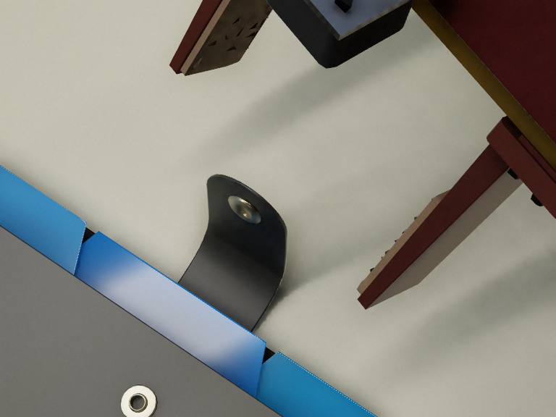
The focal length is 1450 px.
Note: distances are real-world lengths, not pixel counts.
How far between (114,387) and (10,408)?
30 mm

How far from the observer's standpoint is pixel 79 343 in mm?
412

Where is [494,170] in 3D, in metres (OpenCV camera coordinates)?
(0.050, -0.009, 0.334)

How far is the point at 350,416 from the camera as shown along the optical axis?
0.403 metres

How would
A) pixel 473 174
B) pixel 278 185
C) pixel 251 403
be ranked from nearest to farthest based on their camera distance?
pixel 473 174, pixel 251 403, pixel 278 185

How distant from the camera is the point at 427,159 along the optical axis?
42.6 centimetres

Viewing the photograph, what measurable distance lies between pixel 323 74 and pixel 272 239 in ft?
0.214

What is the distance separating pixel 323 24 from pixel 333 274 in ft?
0.422

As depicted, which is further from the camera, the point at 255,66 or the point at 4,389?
the point at 255,66

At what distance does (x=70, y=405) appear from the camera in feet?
1.338

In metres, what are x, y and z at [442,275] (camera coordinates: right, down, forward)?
(0.047, 0.019, 0.416)

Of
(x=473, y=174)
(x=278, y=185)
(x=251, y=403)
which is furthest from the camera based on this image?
(x=278, y=185)

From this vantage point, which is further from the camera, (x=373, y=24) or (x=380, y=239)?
(x=380, y=239)

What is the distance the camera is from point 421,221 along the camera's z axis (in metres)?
0.353

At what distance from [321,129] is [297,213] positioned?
0.027 m

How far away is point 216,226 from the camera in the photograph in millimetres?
414

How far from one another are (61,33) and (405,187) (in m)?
0.118

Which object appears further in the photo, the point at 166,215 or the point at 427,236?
the point at 166,215

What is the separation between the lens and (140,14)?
1.475 feet

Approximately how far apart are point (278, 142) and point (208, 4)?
0.064 m

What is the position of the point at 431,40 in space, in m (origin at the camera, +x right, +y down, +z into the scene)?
(0.046, -0.050, 0.437)

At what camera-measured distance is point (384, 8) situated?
0.303 meters

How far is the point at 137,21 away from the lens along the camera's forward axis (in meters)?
0.449
